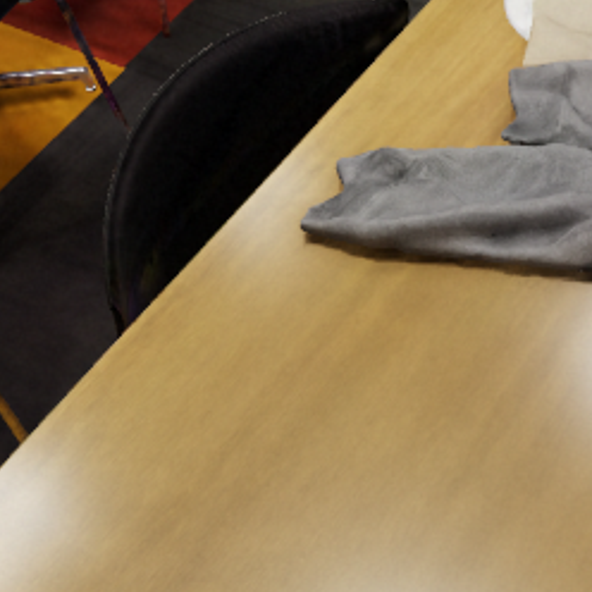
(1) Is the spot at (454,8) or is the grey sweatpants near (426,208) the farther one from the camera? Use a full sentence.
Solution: Between the spot at (454,8) and the grey sweatpants near (426,208), the greater distance from the camera belongs to the spot at (454,8).
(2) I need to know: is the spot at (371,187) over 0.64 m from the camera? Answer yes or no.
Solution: yes
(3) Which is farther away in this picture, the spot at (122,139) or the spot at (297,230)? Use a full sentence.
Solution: For the spot at (122,139) versus the spot at (297,230), the deeper object is the spot at (122,139).
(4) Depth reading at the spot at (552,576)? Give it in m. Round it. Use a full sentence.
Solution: The distance between the lens and the spot at (552,576) is 1.0 m.
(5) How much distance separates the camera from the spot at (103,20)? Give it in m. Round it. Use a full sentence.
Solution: In this image, the depth of the spot at (103,20) is roughly 2.8 m.
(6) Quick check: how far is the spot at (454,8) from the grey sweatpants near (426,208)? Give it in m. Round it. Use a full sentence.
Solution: From the spot at (454,8) to the grey sweatpants near (426,208) it is 0.3 m.
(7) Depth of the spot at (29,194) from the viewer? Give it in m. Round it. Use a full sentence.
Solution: The range from the camera to the spot at (29,194) is 2.5 m.
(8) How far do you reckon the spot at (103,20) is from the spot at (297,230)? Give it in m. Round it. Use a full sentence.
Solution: The real-world distance between the spot at (103,20) and the spot at (297,230) is approximately 1.6 m.
